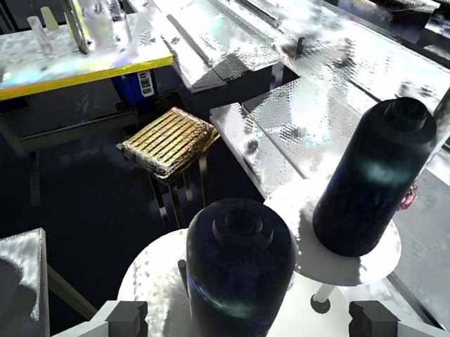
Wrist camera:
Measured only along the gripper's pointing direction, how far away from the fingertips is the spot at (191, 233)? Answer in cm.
1.8 centimeters.

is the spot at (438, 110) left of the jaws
No.

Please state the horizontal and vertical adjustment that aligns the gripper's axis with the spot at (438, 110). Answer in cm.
Right by 17.1 centimeters; up by 10.4 centimeters.

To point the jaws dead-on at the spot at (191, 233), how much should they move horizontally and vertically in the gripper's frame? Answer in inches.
Left by 1.0 inches; up by 1.1 inches.

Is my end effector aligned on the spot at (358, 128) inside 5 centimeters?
No.

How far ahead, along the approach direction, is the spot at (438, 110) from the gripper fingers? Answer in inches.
5.2 inches.

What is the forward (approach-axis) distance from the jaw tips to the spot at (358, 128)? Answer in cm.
8.0 centimeters.

